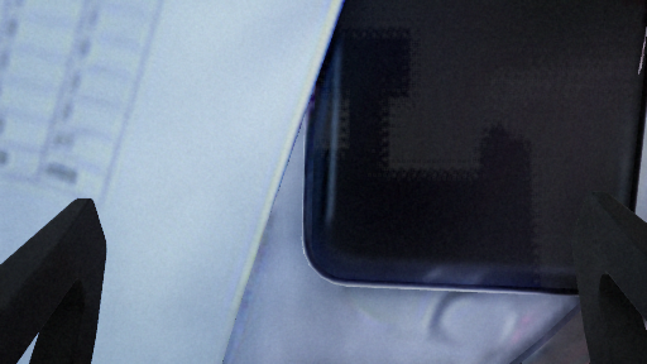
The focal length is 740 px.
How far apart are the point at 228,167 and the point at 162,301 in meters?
0.041

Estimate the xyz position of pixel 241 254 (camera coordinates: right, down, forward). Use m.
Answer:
(-0.020, 0.018, 0.185)

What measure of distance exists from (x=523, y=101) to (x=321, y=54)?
0.163 ft

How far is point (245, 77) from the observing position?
0.585ft

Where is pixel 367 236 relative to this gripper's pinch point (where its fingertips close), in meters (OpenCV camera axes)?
(0.008, 0.007, 0.048)

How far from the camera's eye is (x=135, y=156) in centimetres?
19.0

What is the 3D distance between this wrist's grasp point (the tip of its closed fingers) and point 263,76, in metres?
0.053

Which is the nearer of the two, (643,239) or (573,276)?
(643,239)

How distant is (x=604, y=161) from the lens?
17.9cm

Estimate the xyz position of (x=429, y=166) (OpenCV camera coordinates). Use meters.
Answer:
(0.026, -0.004, 0.181)

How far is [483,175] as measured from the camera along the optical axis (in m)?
0.181

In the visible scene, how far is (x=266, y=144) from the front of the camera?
0.179m

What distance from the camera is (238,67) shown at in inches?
7.03

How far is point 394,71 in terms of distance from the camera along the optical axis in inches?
6.99

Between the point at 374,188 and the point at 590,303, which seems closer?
the point at 590,303

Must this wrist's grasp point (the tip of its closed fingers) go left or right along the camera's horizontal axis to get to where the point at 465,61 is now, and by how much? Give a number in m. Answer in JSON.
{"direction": "right", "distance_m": 0.031}

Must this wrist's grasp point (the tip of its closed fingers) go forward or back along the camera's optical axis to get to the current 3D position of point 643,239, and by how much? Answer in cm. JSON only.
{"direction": "back", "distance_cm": 2.5}

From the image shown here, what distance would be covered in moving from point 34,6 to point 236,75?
0.056 meters

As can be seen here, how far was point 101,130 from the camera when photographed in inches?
7.54

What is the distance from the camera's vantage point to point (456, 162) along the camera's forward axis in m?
0.181

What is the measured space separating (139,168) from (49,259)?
0.078m

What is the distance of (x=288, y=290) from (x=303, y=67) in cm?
6.2

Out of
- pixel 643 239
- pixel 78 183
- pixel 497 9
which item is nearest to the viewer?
pixel 643 239

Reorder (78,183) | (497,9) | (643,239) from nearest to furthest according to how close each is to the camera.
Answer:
(643,239) → (497,9) → (78,183)

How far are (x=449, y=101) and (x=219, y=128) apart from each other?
2.22 inches

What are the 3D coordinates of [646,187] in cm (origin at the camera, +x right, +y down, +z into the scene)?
(8.2, 0.1, 18.9)

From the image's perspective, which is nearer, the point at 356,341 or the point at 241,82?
the point at 241,82
